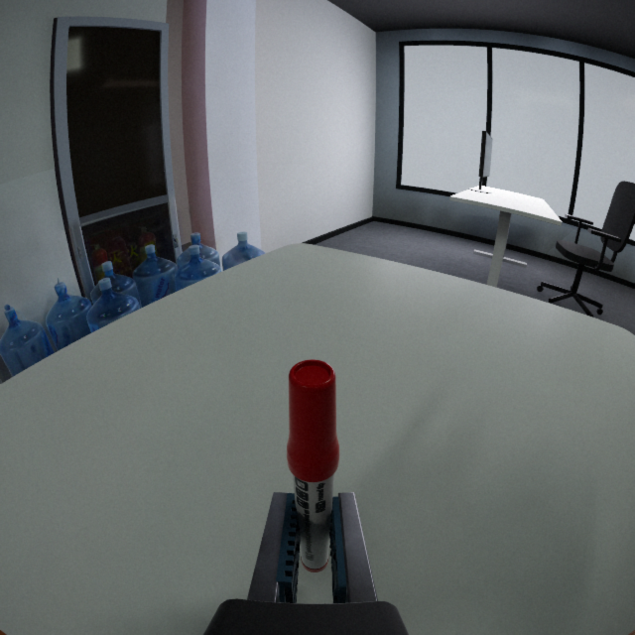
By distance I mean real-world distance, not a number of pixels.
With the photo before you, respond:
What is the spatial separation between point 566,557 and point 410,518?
11.7cm

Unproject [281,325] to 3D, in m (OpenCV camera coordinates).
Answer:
(-0.043, 0.010, 0.383)

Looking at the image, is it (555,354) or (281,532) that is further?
(555,354)

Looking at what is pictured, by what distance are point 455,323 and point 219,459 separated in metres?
0.32

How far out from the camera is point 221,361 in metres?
0.32

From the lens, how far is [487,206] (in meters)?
1.64

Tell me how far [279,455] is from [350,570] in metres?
0.16

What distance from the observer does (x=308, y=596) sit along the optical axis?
0.13 m

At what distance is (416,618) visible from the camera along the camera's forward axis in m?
0.11

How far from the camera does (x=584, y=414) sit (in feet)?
0.76

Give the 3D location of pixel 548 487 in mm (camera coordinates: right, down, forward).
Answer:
(172, 127, 175)

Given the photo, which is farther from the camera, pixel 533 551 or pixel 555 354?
pixel 555 354

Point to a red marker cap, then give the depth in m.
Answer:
(309, 402), 0.065 m

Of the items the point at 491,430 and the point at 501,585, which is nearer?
the point at 501,585

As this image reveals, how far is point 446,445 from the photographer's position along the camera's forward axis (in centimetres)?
22.4

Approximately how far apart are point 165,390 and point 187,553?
16.3 centimetres

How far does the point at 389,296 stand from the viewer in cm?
45.4

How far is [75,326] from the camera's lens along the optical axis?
1.23 metres
